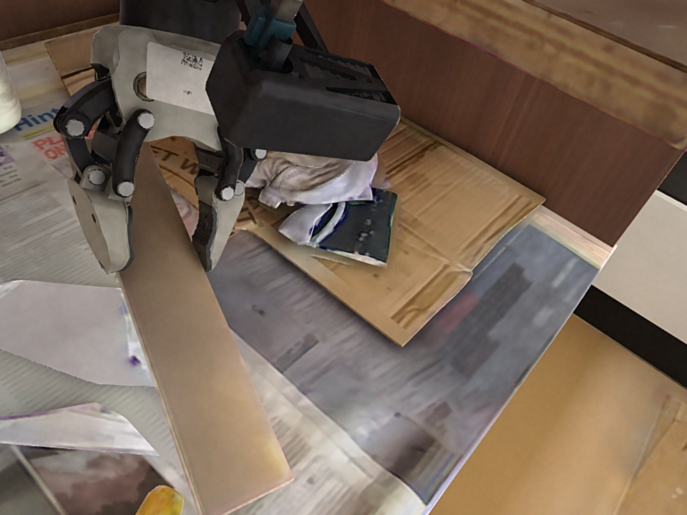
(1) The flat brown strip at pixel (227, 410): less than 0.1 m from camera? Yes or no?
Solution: no
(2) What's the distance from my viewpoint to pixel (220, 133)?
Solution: 0.273 m
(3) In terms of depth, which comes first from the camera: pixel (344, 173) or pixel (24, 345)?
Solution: pixel (24, 345)
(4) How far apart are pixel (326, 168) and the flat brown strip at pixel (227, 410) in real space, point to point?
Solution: 0.275 m
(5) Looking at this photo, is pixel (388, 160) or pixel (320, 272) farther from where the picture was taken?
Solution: pixel (388, 160)
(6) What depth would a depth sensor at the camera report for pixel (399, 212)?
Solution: 0.489 m
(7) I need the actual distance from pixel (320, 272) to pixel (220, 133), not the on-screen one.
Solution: 0.180 m
